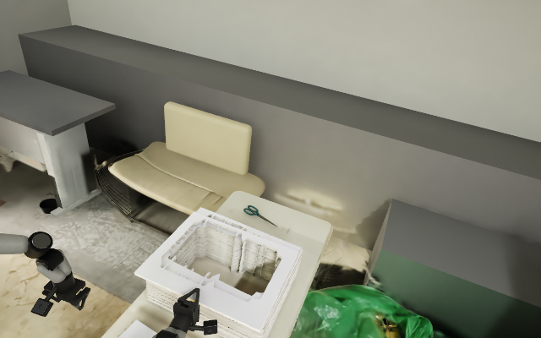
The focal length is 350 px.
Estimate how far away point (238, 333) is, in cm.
119.4
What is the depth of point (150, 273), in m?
1.19
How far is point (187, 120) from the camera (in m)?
2.54
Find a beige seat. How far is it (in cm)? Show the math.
Location: (213, 149)
Opposite edges: (145, 148), (265, 184)
Apparent size = sqrt((265 - 145)^2 + (184 - 148)^2) = 125 px
True size ≈ 98.3 cm
Distance from the camera = focal length * true size / apparent size = 350 * 98.3 / 125 = 275.2 cm
